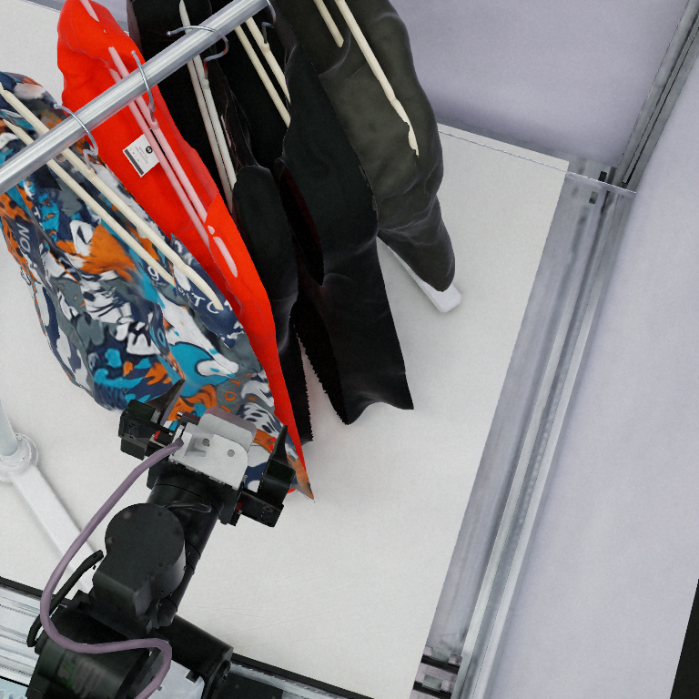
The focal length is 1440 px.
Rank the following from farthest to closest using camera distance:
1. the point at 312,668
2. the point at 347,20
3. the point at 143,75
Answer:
the point at 312,668 → the point at 347,20 → the point at 143,75

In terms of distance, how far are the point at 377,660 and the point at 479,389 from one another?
33.9 cm

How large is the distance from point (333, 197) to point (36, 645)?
0.457 m

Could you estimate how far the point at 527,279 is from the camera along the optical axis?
173.9 centimetres

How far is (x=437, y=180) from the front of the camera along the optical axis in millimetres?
1343

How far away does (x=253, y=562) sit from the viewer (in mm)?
1596

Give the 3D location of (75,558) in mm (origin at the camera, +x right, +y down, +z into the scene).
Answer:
(-300, 229, 1572)

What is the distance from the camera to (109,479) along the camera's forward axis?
162.5 cm

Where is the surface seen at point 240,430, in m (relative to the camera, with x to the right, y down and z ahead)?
(-0.080, 0.060, 1.056)

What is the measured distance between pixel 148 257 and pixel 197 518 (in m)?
0.290

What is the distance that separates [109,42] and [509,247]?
0.633 meters

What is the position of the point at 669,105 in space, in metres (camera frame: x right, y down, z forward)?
(0.361, -0.275, 1.620)

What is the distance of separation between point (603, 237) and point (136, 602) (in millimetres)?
958

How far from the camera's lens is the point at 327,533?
1.612 meters

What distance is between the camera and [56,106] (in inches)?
46.86

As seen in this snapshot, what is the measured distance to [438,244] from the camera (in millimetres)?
1441

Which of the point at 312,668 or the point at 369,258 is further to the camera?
the point at 312,668

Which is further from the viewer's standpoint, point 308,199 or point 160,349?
point 160,349

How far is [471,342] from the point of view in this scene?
1.705m

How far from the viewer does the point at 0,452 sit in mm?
1579

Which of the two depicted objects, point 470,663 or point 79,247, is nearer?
point 79,247

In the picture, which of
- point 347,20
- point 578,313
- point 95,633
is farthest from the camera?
point 578,313

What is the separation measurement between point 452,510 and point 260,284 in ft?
1.631
